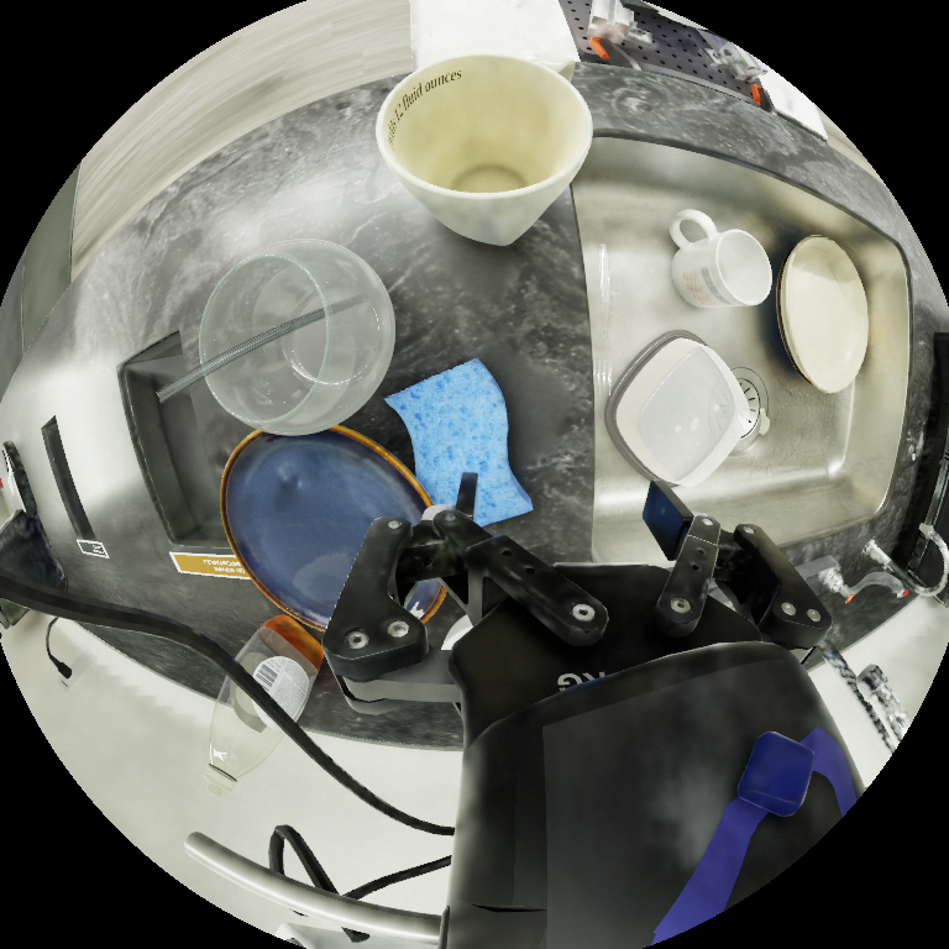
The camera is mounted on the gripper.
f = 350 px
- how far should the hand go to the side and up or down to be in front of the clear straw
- Just 17.2 centimeters to the left and 7.5 centimeters up.
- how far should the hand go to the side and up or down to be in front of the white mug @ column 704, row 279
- About 18.0 centimeters to the right and 14.7 centimeters up.
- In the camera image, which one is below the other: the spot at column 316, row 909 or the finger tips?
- In the camera image, the spot at column 316, row 909 is below the finger tips.
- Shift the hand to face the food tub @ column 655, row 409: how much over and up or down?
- That's 13.2 centimeters to the right and 0.2 centimeters up.
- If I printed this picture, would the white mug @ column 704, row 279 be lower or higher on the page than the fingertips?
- In the picture, the white mug @ column 704, row 279 appears higher than the fingertips.
